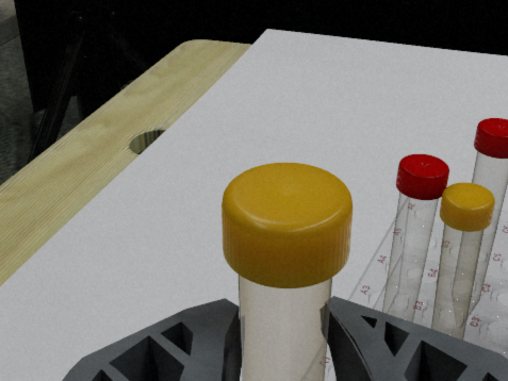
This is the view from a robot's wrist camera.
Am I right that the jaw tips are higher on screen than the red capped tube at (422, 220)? no
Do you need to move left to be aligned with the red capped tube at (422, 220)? no
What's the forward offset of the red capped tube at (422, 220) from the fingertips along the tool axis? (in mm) 161 millimeters
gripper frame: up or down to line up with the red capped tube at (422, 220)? down
